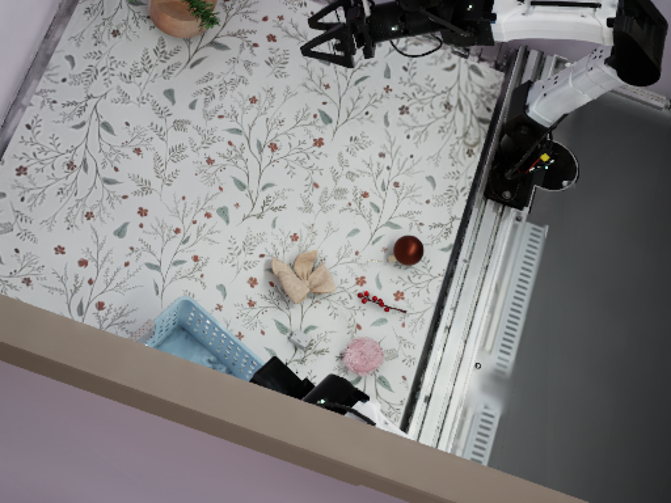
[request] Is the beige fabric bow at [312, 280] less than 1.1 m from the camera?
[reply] nope
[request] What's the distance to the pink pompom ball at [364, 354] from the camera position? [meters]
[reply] 2.31
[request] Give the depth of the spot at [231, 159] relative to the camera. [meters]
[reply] 2.47
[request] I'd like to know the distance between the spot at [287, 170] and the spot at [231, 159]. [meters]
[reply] 0.09
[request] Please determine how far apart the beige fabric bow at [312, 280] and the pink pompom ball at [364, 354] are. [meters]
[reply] 0.15
